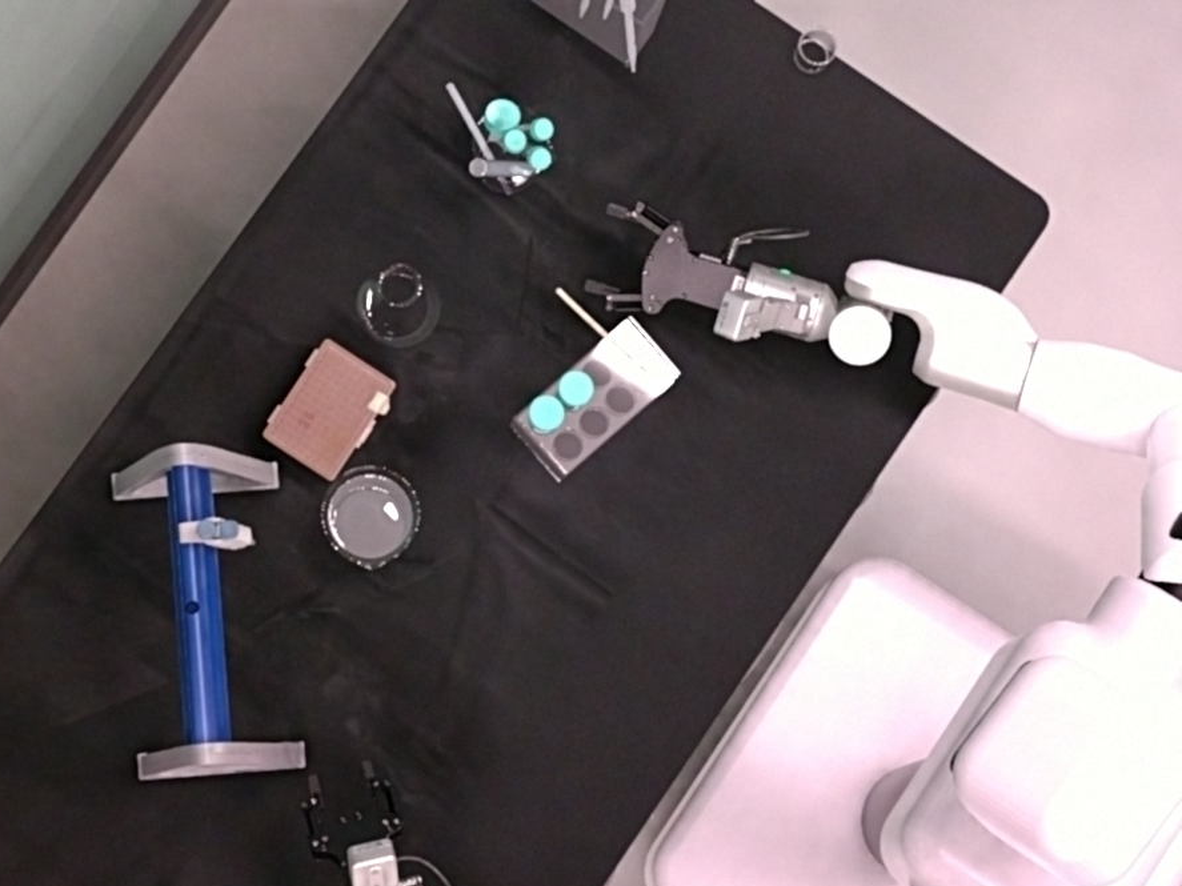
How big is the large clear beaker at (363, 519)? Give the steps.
Real span ≈ 9.5 cm
Edges: (334, 550), (404, 479)
Span in pixels = √((404 - 334)² + (550 - 479)²) = 100 px
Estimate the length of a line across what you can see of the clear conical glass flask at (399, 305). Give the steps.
Real span ≈ 8.3 cm
Edges: (355, 305), (440, 305)
Span in pixels = 440 - 355 = 85 px
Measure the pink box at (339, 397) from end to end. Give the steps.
Real span ≈ 11.4 cm
Edges: (298, 459), (363, 362)
Span in pixels = √((363 - 298)² + (459 - 362)²) = 117 px
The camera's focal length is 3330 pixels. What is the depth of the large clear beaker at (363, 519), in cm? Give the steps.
Depth = focal length · real span / span in pixels = 3330 · 9.5 / 100 = 316.4 cm
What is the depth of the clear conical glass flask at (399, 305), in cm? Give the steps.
Depth = focal length · real span / span in pixels = 3330 · 8.3 / 85 = 325.2 cm
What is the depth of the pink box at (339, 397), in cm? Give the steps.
Depth = focal length · real span / span in pixels = 3330 · 11.4 / 117 = 324.5 cm
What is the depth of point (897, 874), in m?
2.91
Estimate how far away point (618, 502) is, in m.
3.29
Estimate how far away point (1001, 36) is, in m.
4.12
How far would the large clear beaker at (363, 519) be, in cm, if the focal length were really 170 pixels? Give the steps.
Depth = focal length · real span / span in pixels = 170 · 9.5 / 100 = 16.1 cm
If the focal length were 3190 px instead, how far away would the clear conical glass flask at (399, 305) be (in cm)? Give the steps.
Depth = focal length · real span / span in pixels = 3190 · 8.3 / 85 = 311.5 cm
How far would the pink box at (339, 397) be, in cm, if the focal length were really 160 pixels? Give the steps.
Depth = focal length · real span / span in pixels = 160 · 11.4 / 117 = 15.6 cm
